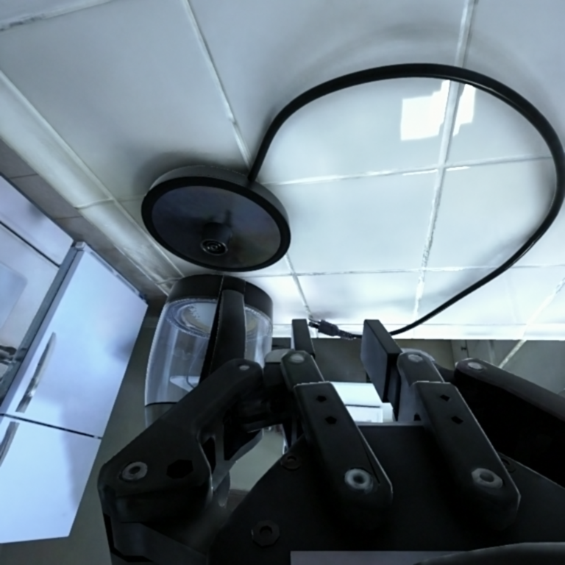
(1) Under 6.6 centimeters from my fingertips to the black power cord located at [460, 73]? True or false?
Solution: false
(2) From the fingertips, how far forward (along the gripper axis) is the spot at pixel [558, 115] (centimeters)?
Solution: 9.9 centimeters
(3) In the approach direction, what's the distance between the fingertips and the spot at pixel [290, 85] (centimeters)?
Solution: 11.0 centimeters
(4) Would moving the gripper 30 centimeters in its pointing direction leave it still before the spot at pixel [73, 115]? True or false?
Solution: false
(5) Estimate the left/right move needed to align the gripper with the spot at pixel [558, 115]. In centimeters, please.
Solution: right 16.2 centimeters
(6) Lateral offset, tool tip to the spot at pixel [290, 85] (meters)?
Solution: left 0.017 meters
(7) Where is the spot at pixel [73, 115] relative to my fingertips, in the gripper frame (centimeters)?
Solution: left 18.4 centimeters, then up 12.2 centimeters, then forward 15.0 centimeters
